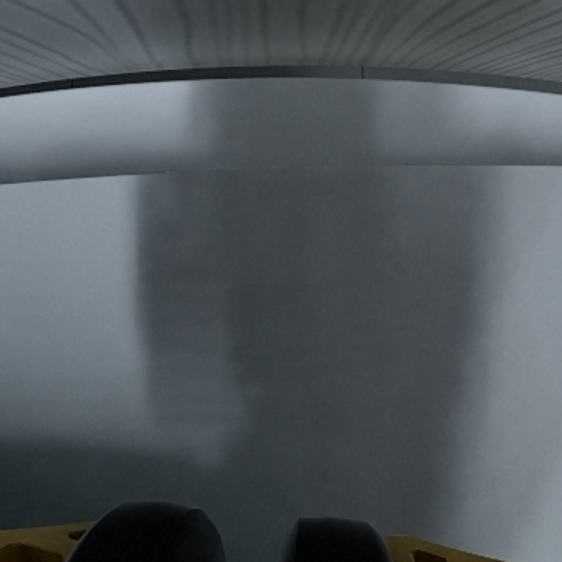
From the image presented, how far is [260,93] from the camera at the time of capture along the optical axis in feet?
0.704

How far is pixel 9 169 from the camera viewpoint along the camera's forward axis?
0.705ft

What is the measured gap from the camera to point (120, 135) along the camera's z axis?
0.215 metres

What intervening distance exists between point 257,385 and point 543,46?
0.598 ft

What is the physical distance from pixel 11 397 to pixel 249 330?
0.357ft

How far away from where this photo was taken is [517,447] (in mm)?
195

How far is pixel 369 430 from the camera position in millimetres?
186

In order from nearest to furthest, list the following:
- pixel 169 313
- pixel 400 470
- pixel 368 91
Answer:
1. pixel 169 313
2. pixel 400 470
3. pixel 368 91

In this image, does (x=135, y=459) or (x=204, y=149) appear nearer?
(x=135, y=459)

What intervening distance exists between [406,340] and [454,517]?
0.105 meters

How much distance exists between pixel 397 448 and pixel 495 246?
0.095 m

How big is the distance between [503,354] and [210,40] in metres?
0.178

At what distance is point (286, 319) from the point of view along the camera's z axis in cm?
17.2

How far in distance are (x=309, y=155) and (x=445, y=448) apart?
153 mm

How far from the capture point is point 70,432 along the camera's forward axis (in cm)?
17.9

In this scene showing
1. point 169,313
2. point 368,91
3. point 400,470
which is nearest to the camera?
point 169,313

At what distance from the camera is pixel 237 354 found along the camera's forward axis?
17.4 centimetres

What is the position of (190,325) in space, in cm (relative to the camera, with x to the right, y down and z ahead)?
(-3.3, 1.7, 17.1)

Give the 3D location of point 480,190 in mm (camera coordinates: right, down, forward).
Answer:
(77, -34, 165)

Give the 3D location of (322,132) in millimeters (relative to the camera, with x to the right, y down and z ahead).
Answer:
(20, -73, 221)

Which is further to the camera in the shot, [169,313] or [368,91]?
[368,91]

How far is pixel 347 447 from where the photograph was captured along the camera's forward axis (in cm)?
18.7

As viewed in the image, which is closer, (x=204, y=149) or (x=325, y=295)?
(x=325, y=295)
